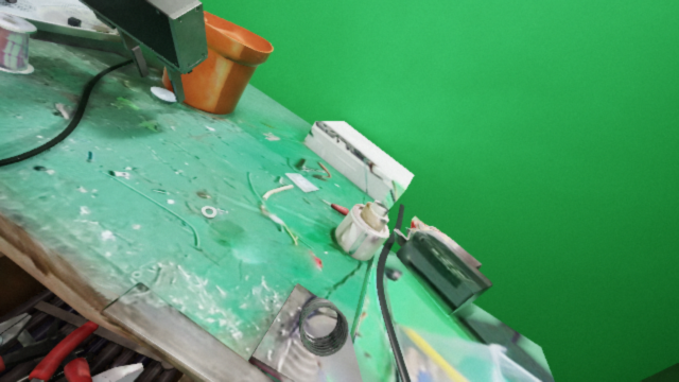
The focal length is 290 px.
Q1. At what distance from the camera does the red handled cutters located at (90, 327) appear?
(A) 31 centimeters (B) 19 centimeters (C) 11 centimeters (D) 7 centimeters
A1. (A) 31 centimeters

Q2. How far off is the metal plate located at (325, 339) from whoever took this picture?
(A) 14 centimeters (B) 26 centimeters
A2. (B) 26 centimeters

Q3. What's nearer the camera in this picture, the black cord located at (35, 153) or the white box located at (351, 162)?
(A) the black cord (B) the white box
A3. (A) the black cord

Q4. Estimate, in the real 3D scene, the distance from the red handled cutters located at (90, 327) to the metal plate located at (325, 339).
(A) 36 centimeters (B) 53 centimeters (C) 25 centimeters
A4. (C) 25 centimeters

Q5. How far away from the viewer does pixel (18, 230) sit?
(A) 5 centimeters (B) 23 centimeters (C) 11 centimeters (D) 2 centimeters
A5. (B) 23 centimeters

